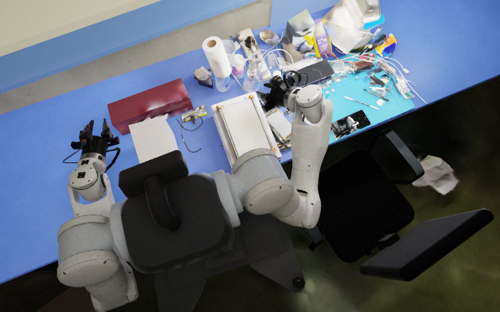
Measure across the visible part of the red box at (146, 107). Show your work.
True size ~ 30.2 cm
Endpoints: (111, 121), (187, 93)
Size in pixels = sqrt((187 - 111)**2 + (121 - 93)**2) = 81 px
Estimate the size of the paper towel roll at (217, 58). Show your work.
True size ~ 16.1 cm
Endpoints: (209, 37), (225, 77)
Size in pixels = sqrt((225 - 209)**2 + (77 - 37)**2) = 43 px
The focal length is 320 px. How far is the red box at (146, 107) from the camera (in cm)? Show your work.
Distance = focal length * true size / size in pixels = 320 * 30.2 / 81 = 119.3 cm
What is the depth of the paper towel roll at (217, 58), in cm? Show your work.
Distance = focal length * true size / size in pixels = 320 * 16.1 / 43 = 119.8 cm
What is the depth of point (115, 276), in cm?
74.7
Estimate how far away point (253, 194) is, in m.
0.660
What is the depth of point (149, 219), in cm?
61.8
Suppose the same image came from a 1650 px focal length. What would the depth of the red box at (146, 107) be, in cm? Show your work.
Distance = focal length * true size / size in pixels = 1650 * 30.2 / 81 = 615.2 cm
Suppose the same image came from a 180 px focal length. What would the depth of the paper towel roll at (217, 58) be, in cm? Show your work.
Distance = focal length * true size / size in pixels = 180 * 16.1 / 43 = 67.4 cm
